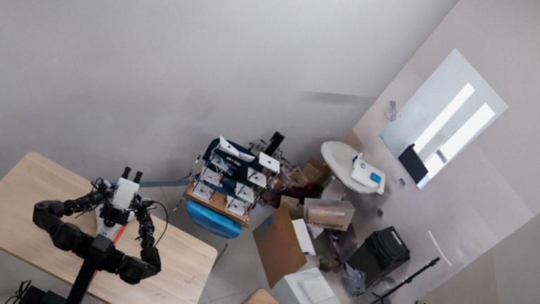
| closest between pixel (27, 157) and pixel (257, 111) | Pixel (27, 157) |
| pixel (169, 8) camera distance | 2.83 m |
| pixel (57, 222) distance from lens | 2.17 m |
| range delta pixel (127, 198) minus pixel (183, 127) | -1.10 m |
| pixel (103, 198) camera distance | 2.51 m |
